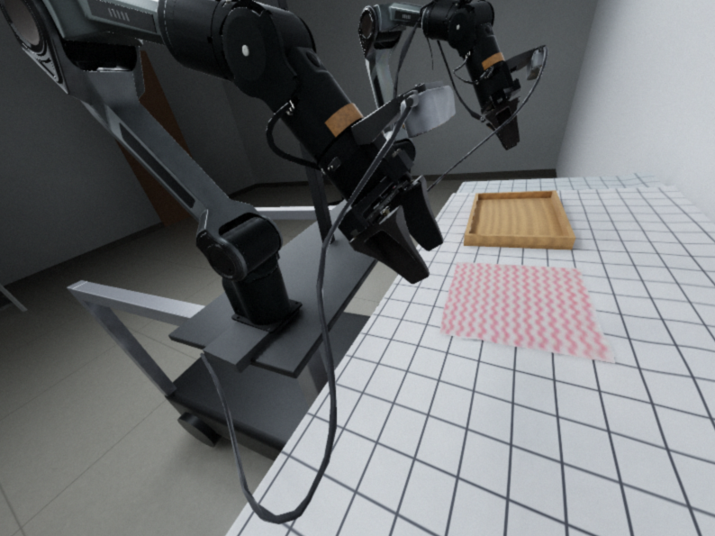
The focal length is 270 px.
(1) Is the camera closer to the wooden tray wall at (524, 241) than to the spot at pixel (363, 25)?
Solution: yep
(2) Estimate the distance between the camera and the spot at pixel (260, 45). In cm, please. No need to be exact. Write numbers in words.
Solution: twenty-two centimetres
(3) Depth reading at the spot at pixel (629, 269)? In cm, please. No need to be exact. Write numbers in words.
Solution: forty-six centimetres
